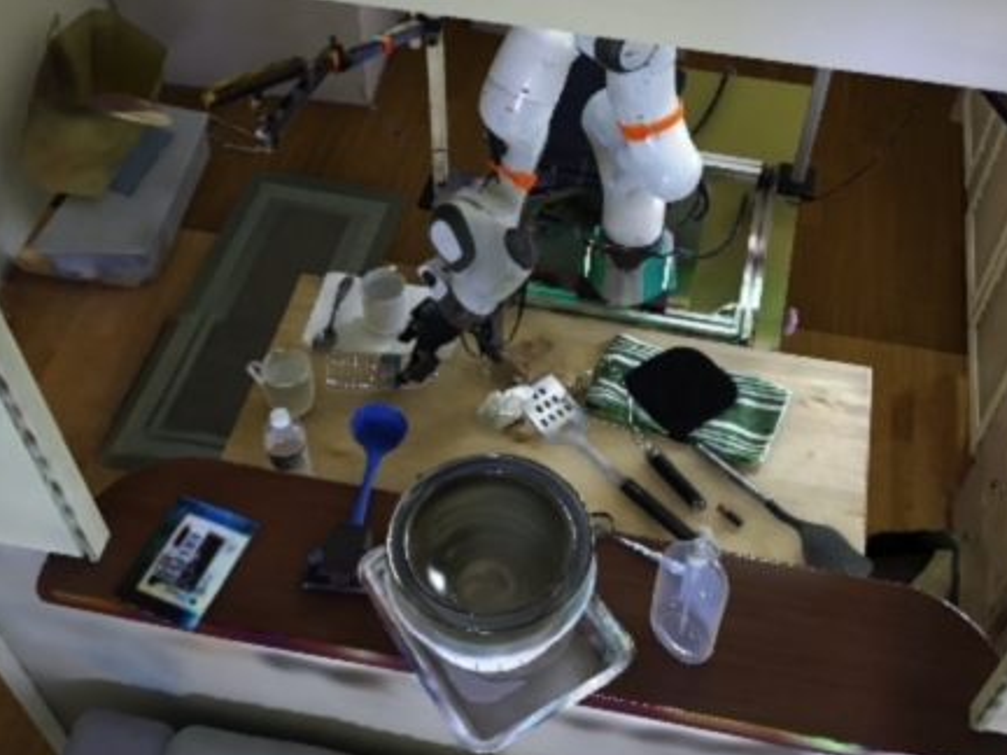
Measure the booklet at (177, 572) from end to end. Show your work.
Actual span ≈ 18.2 cm
Opposite edges: (151, 614), (218, 508)
Apparent span = √((218 − 151)² + (614 − 508)²) = 125 px
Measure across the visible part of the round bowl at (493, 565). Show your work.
Actual span ≈ 21.4 cm
Opposite edges: (412, 510), (561, 584)
Apparent span = √((561 − 412)² + (584 − 510)²) = 166 px
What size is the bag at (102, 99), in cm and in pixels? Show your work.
Actual span ≈ 51.5 cm
Opposite edges: (79, 195), (123, 19)
Apparent span = √((123 − 79)² + (195 − 19)²) = 181 px
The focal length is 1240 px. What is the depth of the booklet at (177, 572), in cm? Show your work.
Depth = focal length × actual span / apparent span = 1240 × 18.2 / 125 = 180.5 cm
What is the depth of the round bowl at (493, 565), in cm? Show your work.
Depth = focal length × actual span / apparent span = 1240 × 21.4 / 166 = 159.9 cm
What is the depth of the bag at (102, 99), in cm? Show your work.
Depth = focal length × actual span / apparent span = 1240 × 51.5 / 181 = 352.8 cm
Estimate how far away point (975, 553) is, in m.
2.83
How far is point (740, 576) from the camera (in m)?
1.75
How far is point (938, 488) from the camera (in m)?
3.17
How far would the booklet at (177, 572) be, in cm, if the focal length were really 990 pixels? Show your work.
Depth = focal length × actual span / apparent span = 990 × 18.2 / 125 = 144.1 cm
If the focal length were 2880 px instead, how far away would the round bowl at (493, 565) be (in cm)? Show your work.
Depth = focal length × actual span / apparent span = 2880 × 21.4 / 166 = 371.3 cm
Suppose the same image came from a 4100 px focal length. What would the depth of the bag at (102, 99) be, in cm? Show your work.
Depth = focal length × actual span / apparent span = 4100 × 51.5 / 181 = 1166.6 cm
